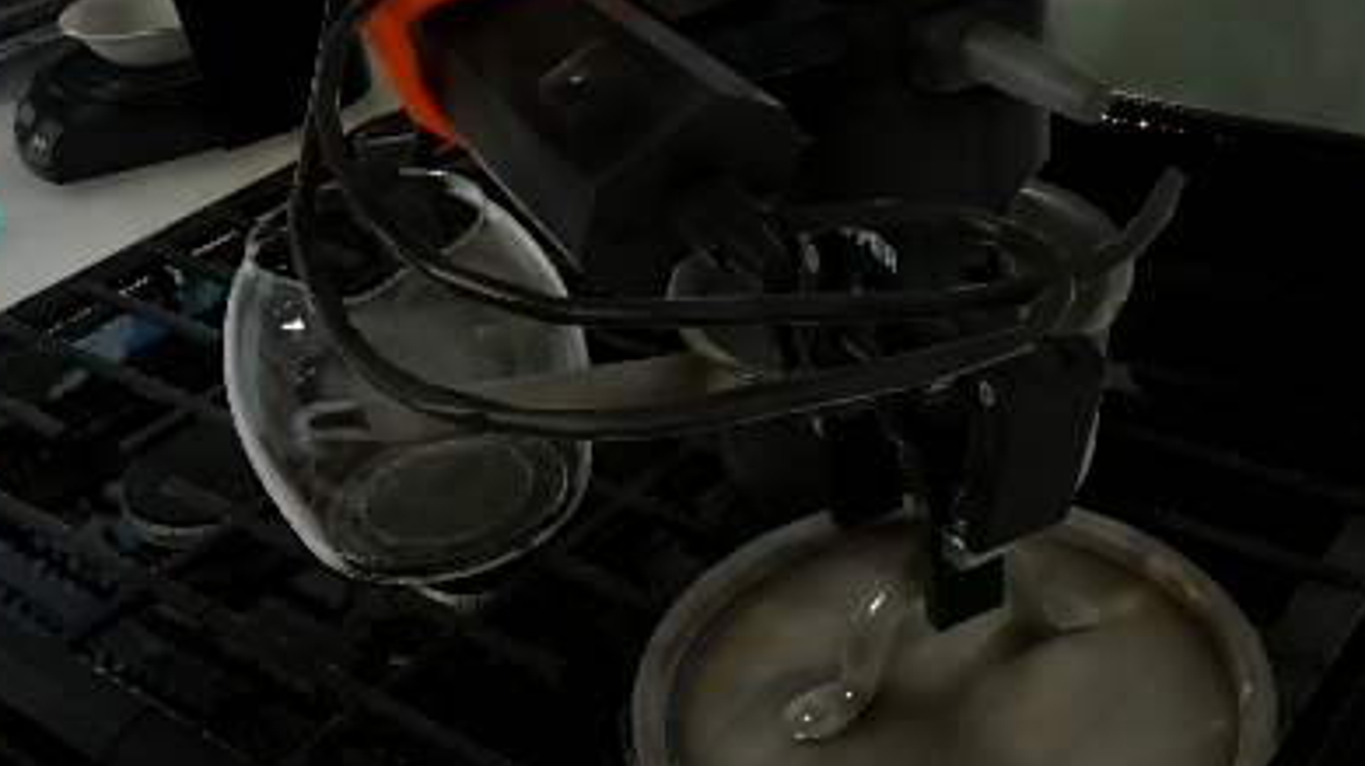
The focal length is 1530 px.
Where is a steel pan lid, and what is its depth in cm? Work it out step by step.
Location: (1013, 743)
Edges: (633, 690), (1273, 743)
Size in pixels = √((1273 - 633)² + (743 - 690)²) = 642 px
Real size ≈ 19.3 cm
Depth = focal length · real size / size in pixels = 1530 · 19.3 / 642 = 46.0 cm
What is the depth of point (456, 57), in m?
0.30
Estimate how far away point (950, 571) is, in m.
0.41
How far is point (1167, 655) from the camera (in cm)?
47.4
